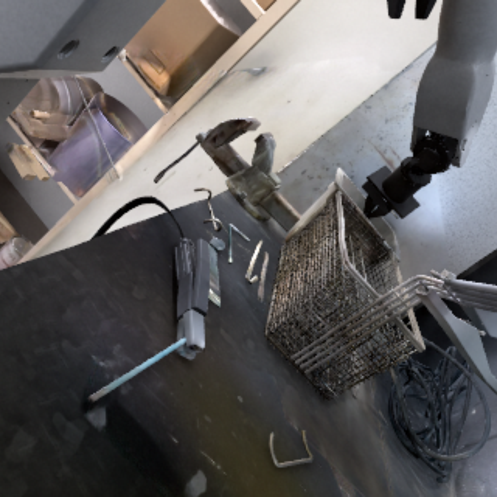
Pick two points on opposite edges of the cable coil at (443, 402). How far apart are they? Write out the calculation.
True size ≈ 15.5 cm
Edges: (399, 439), (473, 378)
Size in pixels = √((473 − 399)² + (439 − 378)²) = 96 px
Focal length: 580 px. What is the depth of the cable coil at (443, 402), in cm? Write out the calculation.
Depth = focal length × true size ÷ size in pixels = 580 × 15.5 ÷ 96 = 93.6 cm
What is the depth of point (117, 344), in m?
0.520
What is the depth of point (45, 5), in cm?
63.6
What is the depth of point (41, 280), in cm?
49.7
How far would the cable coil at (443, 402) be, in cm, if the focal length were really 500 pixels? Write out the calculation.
Depth = focal length × true size ÷ size in pixels = 500 × 15.5 ÷ 96 = 80.7 cm
